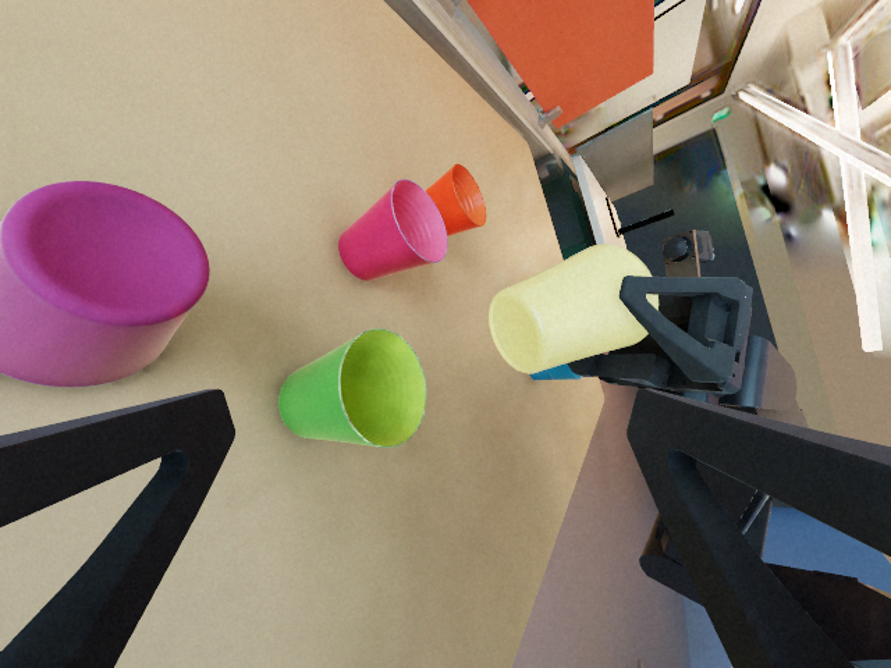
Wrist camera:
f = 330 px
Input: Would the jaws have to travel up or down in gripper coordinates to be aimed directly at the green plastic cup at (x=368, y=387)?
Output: down
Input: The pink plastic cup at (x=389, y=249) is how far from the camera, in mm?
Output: 284
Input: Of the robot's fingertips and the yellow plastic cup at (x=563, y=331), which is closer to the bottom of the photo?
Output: The robot's fingertips.
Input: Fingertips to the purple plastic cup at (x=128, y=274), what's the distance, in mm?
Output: 127
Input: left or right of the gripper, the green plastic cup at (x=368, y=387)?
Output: left
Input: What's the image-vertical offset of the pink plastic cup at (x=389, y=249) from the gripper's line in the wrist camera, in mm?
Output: up by 5
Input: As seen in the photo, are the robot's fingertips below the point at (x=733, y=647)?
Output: No.
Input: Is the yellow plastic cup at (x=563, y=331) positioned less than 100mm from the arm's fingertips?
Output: No.
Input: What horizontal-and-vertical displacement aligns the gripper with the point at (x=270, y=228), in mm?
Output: left by 137, then up by 22
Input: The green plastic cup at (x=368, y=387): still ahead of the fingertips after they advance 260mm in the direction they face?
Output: No.
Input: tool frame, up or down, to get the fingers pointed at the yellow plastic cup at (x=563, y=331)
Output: down
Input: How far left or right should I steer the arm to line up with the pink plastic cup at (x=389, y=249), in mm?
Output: left by 45
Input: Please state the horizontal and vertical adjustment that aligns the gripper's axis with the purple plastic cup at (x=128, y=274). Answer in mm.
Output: left by 113, then up by 22
